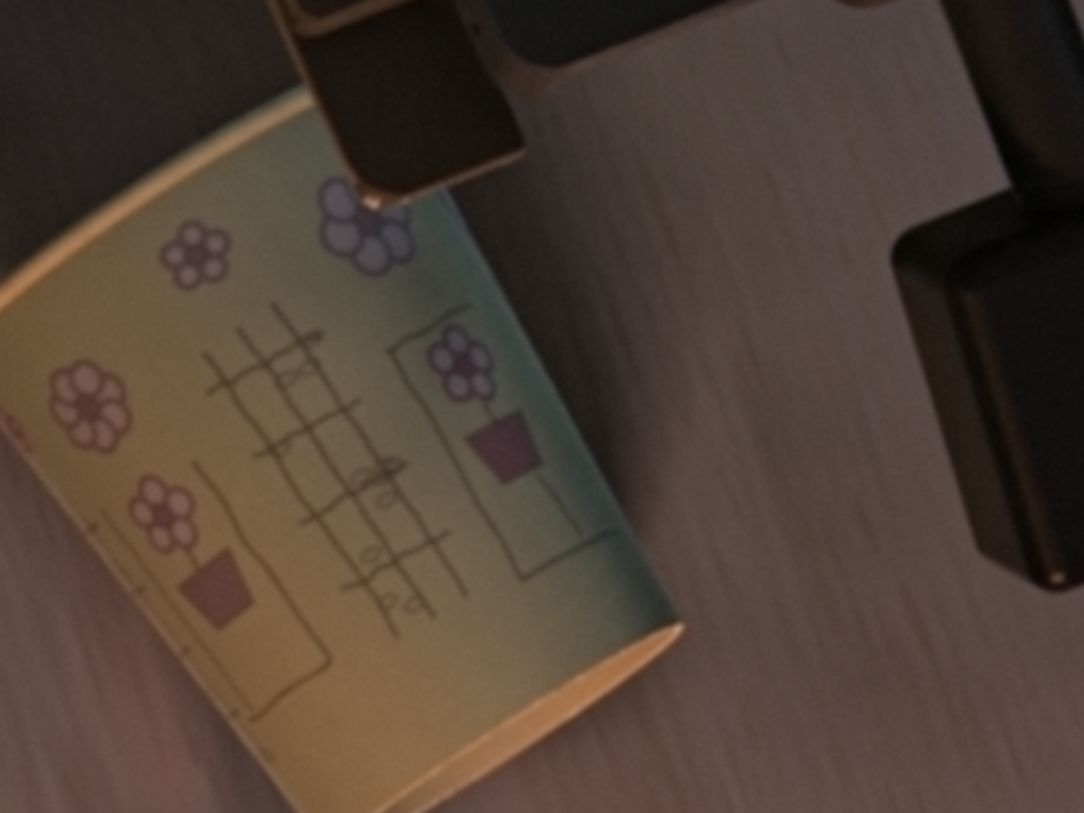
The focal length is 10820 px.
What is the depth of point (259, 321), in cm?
138.0
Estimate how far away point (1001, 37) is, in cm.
121.1
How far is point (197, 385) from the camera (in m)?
1.381
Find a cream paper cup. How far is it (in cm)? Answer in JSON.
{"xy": [440, 577], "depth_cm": 137.9}
